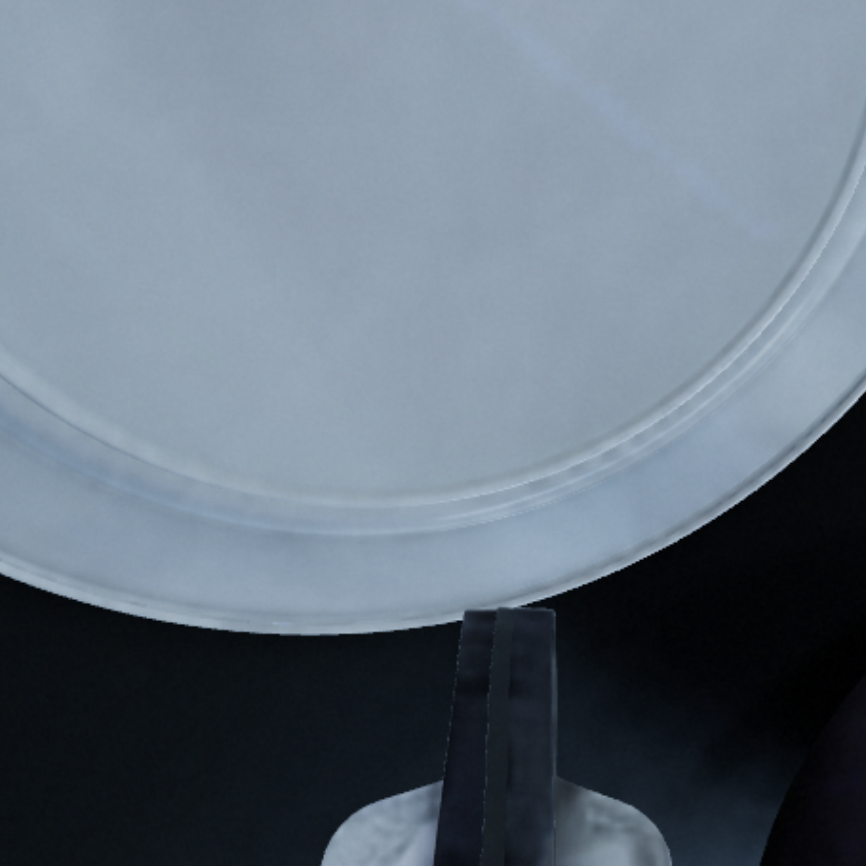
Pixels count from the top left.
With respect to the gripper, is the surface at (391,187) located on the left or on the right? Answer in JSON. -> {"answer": "left"}
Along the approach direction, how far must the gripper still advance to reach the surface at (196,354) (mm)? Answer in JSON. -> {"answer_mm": 12}
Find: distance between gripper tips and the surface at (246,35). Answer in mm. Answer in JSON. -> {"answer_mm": 85}
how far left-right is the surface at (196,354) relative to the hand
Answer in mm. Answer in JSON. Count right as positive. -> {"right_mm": -39}
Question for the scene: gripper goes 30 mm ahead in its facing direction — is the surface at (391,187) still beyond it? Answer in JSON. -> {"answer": false}
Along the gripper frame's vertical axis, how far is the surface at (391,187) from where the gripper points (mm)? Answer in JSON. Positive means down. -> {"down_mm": -60}
